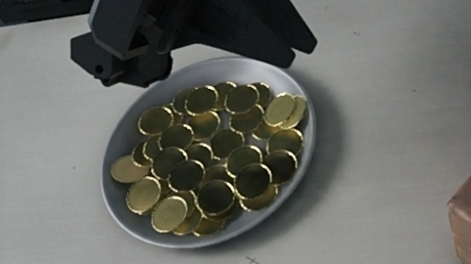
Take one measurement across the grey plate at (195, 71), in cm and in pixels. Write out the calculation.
Physical size ≈ 20.1 cm
Opposite edges: (110, 213), (307, 91)
Apparent size = √((307 - 110)² + (213 - 91)²) = 232 px
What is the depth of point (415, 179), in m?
0.505
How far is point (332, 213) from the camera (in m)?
0.508
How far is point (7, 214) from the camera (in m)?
0.593
